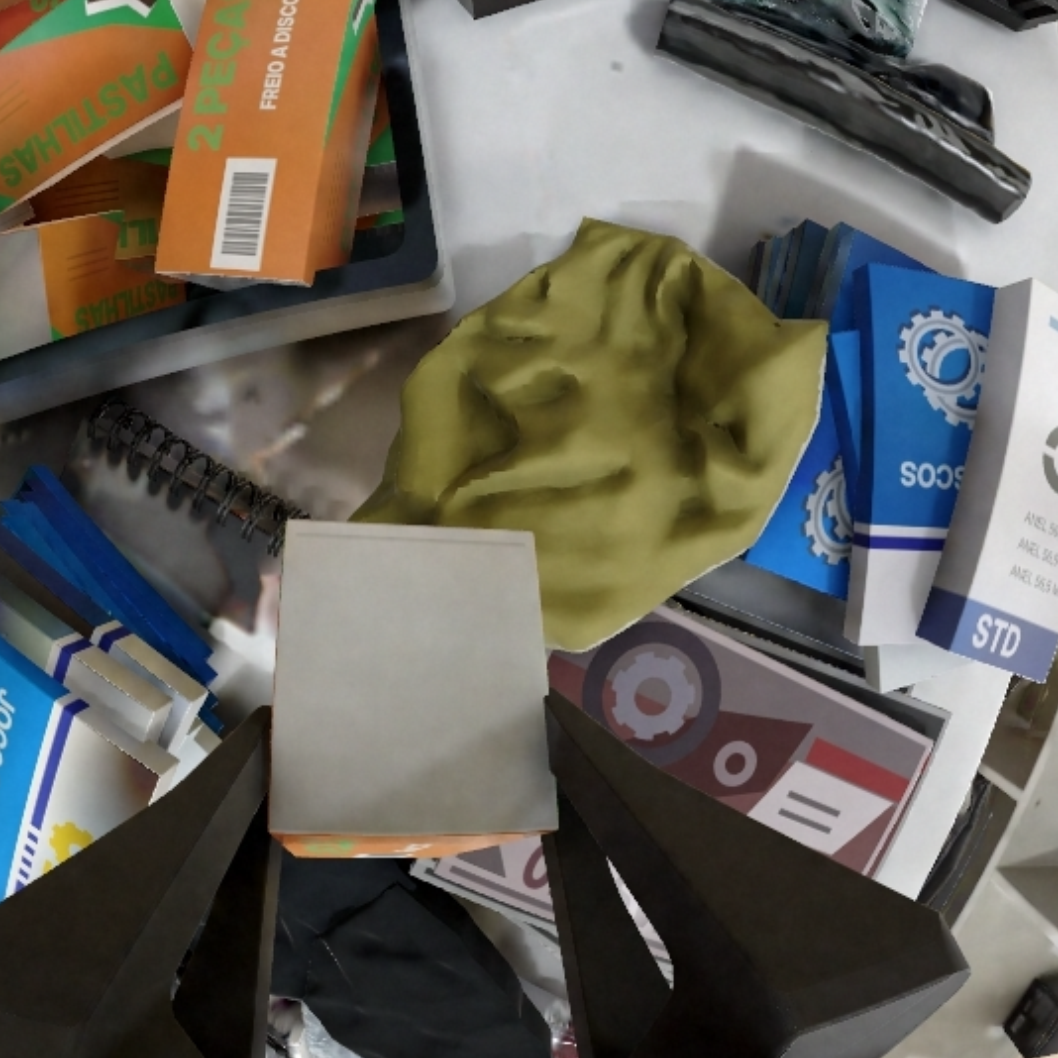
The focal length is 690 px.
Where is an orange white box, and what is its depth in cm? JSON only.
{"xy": [397, 690], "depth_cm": 10.1}
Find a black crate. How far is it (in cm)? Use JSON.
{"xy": [54, 371], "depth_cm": 19.7}
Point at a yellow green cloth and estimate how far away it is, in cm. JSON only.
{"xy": [573, 434], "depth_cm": 19.6}
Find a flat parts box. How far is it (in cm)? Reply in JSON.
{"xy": [928, 325], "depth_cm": 17.4}
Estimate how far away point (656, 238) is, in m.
0.258
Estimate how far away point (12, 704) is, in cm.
17.7
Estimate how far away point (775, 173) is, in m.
0.263
